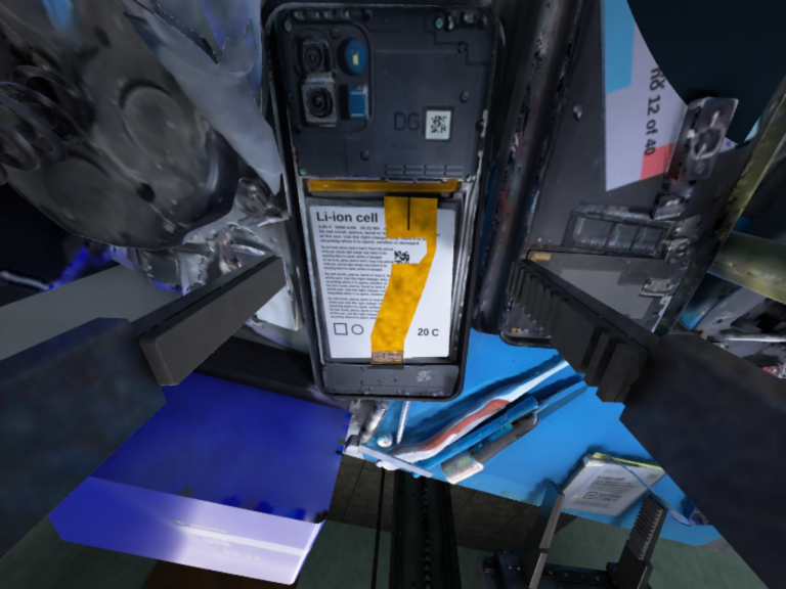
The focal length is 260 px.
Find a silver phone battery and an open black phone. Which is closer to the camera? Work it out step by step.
Silver phone battery: at (617, 490), depth ≈ 21.8 cm
Open black phone: at (357, 146), depth ≈ 9.8 cm
Compare the depths: 9.8 < 21.8
Closer to the camera: open black phone
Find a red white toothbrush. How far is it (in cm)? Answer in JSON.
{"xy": [431, 446], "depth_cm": 18.6}
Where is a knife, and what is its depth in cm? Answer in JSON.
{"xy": [551, 405], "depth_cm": 17.4}
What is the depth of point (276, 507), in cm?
11.0
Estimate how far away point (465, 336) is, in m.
0.135
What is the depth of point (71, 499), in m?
0.112
